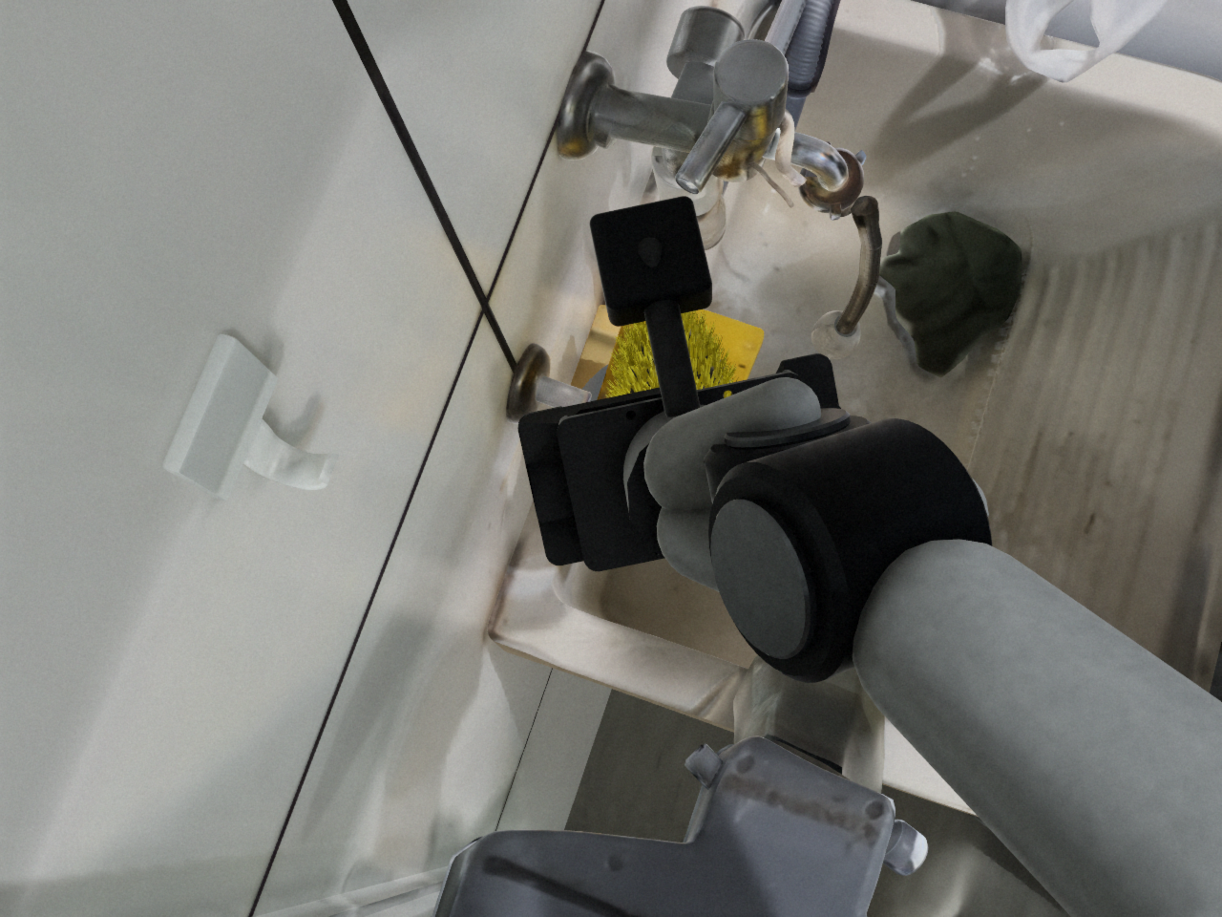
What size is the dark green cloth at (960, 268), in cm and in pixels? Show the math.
Actual size: about 10.5 cm
Edge pixels: (900, 323), (1001, 232)
Size in the image = sqrt((1001 - 900)^2 + (323 - 232)^2) = 136 px
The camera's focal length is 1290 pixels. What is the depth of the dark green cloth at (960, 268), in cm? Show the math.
Depth = focal length * actual size / size in the image = 1290 * 10.5 / 136 = 99.6 cm
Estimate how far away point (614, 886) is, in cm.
51.7
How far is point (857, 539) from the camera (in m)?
0.336
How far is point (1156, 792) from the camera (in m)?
0.268
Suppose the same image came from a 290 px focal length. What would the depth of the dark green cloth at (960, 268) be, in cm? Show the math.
Depth = focal length * actual size / size in the image = 290 * 10.5 / 136 = 22.4 cm
